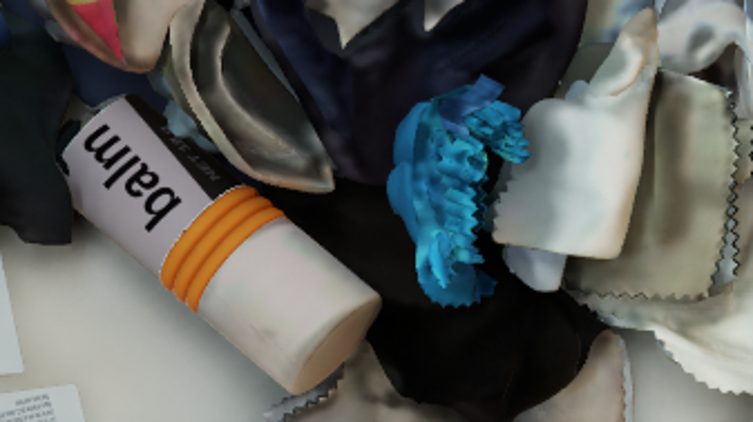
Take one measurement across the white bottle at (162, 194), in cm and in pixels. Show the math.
Physical size ~ 3.2 cm
Opposite edges: (118, 245), (203, 149)
Size in the image = sqrt((203 - 118)**2 + (245 - 149)**2) = 128 px
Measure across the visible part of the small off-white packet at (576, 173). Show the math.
Physical size ~ 7.3 cm
Opposite edges: (524, 281), (654, 14)
Size in the image = sqrt((654 - 524)**2 + (281 - 14)**2) = 297 px
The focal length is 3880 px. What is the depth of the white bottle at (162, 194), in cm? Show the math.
Distance = focal length * physical size / size in the image = 3880 * 3.2 / 128 = 97.0 cm
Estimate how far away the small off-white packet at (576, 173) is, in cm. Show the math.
Distance = focal length * physical size / size in the image = 3880 * 7.3 / 297 = 95.4 cm
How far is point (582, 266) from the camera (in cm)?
95.7
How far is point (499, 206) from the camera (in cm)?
93.3
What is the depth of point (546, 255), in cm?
94.3
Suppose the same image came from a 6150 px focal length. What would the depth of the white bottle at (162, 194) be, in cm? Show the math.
Distance = focal length * physical size / size in the image = 6150 * 3.2 / 128 = 153.8 cm
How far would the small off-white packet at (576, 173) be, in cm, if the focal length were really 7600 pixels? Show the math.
Distance = focal length * physical size / size in the image = 7600 * 7.3 / 297 = 186.8 cm
